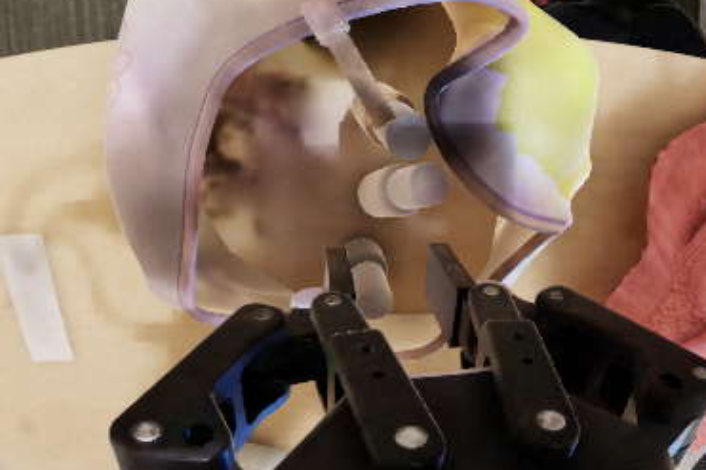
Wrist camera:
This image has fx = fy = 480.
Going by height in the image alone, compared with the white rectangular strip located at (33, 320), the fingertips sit higher.
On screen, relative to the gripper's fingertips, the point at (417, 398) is lower.
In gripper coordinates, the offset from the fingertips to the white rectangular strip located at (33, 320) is 0.21 meters to the left, 0.08 meters down and 0.09 meters forward.
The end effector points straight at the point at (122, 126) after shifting 0.09 meters to the left and 0.05 meters up.
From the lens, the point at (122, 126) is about 0.16 meters away.
